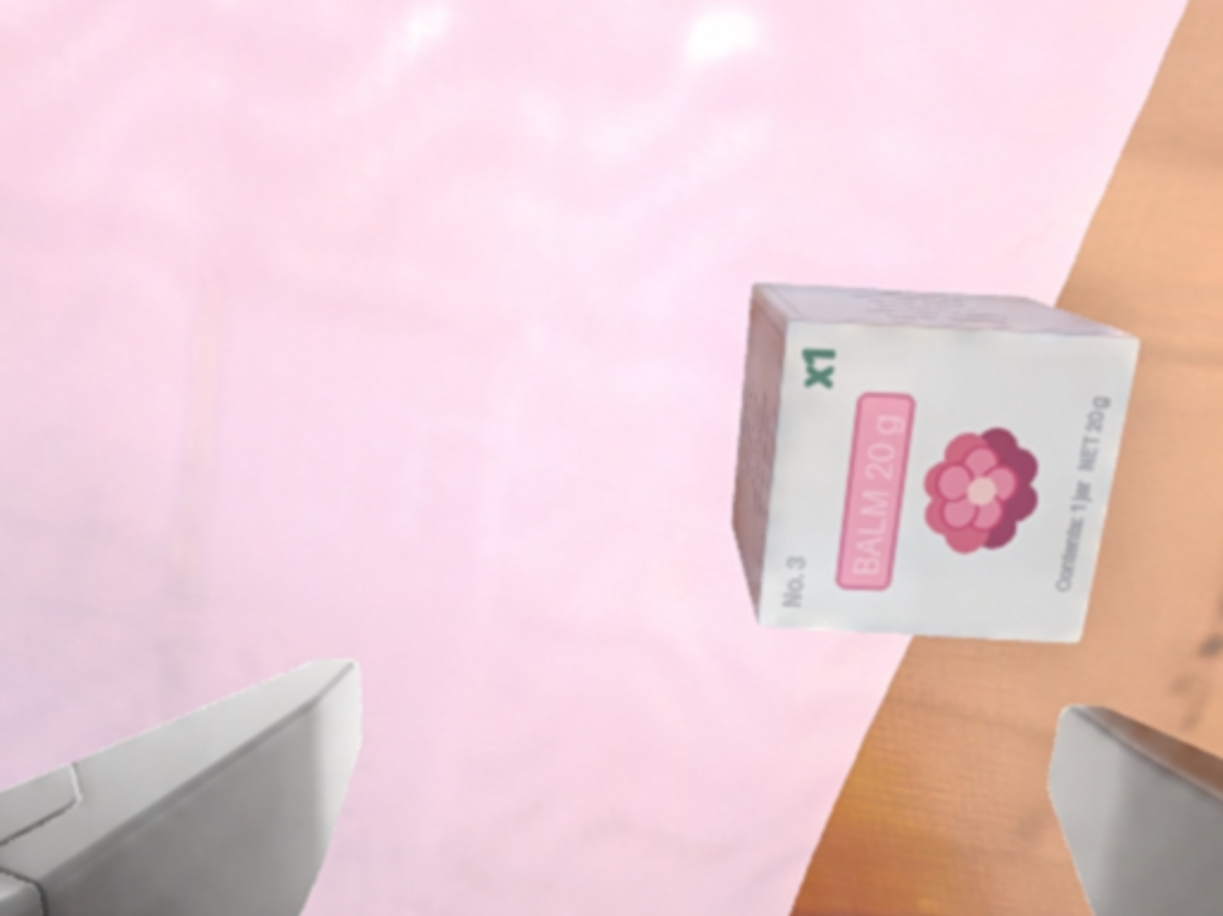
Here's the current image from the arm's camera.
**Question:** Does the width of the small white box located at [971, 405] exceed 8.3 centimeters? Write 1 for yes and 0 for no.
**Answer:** 0

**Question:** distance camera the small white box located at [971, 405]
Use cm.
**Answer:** 13.3

